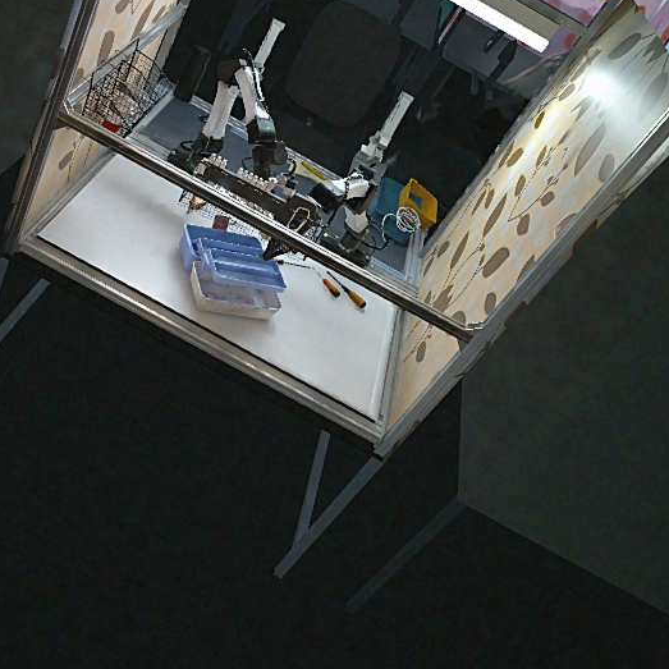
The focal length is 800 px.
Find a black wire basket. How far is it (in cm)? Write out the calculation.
Location: (133, 124)
Edge pixels: (101, 65), (145, 118)
Span in the image = √((145 - 101)² + (118 - 65)²) = 69 px
True span ≈ 18.4 cm
Depth = focal length · true span / span in the image = 800 · 18.4 / 69 = 213.3 cm
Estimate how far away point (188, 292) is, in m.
2.347
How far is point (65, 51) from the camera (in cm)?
189.4
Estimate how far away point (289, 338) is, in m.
2.394
